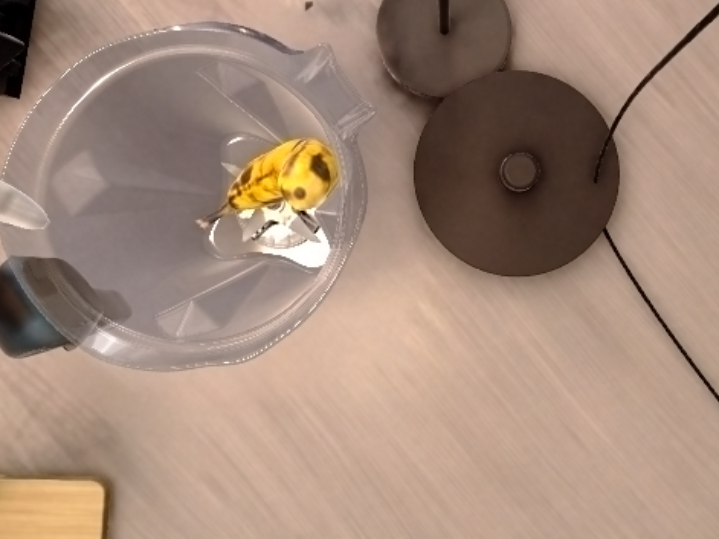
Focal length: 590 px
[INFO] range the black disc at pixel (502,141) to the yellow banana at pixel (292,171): 211 millimetres
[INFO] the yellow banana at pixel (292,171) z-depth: 345 millimetres
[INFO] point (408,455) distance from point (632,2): 446 millimetres
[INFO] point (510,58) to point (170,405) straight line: 415 millimetres
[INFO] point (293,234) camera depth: 509 millimetres
